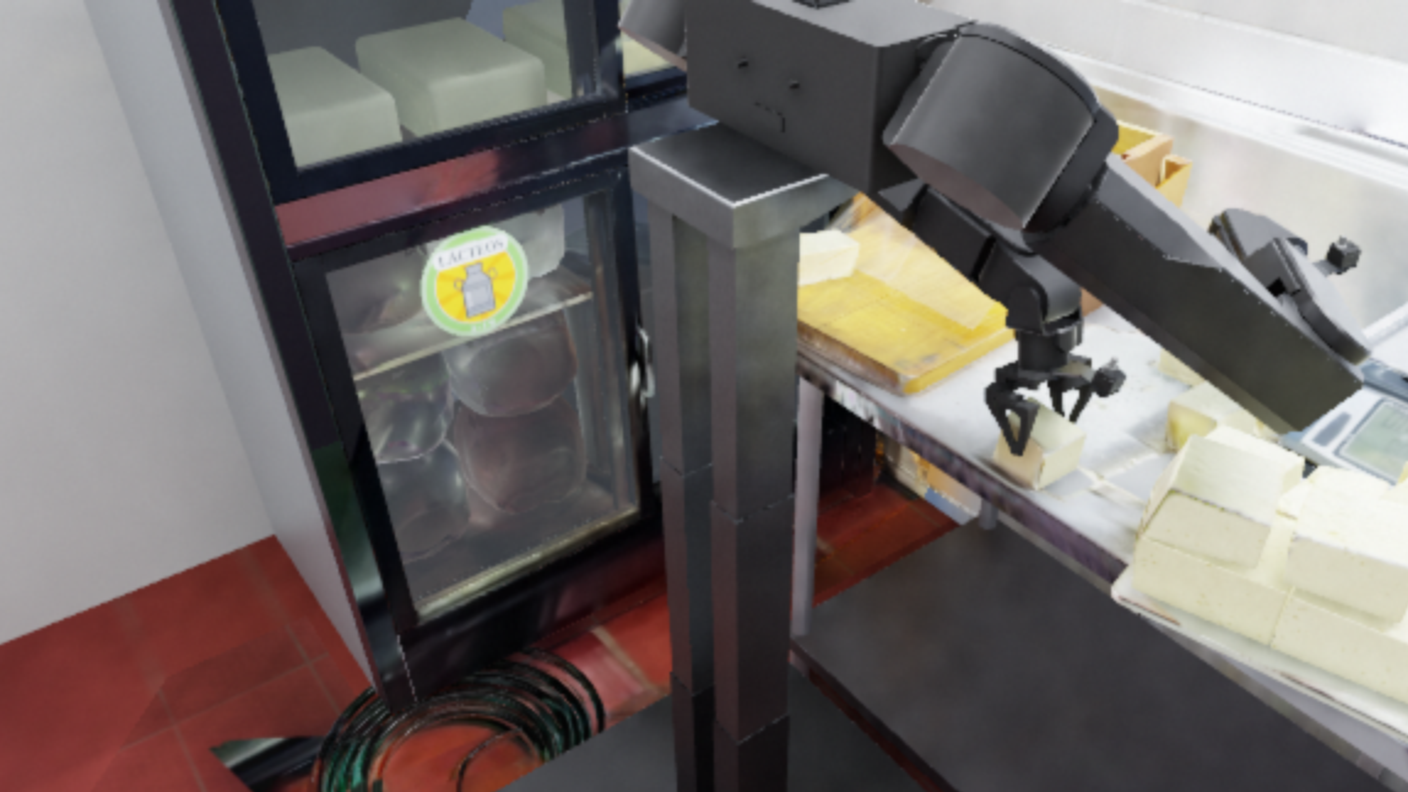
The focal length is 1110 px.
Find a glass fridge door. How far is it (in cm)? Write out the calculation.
Pixel: (516, 388)
Opposite edges: (343, 447), (652, 358)
Apparent size = √((652 - 343)² + (447 - 358)²) = 322 px
Physical size ≈ 56.4 cm
Depth = focal length · physical size / apparent size = 1110 · 56.4 / 322 = 194.4 cm
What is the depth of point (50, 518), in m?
2.224
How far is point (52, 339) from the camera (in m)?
2.058
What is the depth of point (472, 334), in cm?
175.2
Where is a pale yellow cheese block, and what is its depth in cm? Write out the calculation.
Pixel: (1065, 445)
Opposite edges: (1019, 478), (1060, 416)
Apparent size = √((1060 - 1019)² + (478 - 416)²) = 74 px
Physical size ≈ 8.8 cm
Depth = focal length · physical size / apparent size = 1110 · 8.8 / 74 = 132.0 cm
